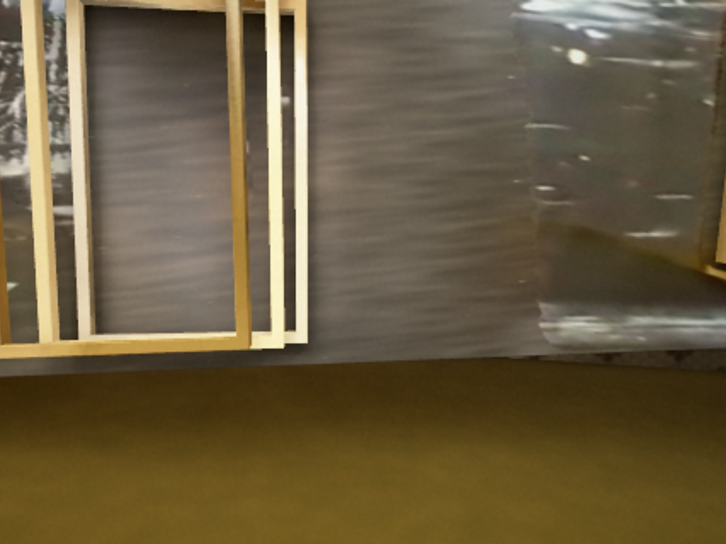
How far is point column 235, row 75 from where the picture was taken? Point column 235, row 75 has a depth from the camera of 430 millimetres.
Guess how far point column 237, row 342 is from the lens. From the lens, point column 237, row 342 is about 449 millimetres away.
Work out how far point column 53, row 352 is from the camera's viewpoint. From the viewpoint of this photo, point column 53, row 352 is 433 millimetres away.
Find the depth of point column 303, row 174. The distance between the lens and point column 303, row 174 is 495 millimetres.
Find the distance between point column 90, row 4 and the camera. The z-distance from the camera to point column 90, row 4 is 483 millimetres.
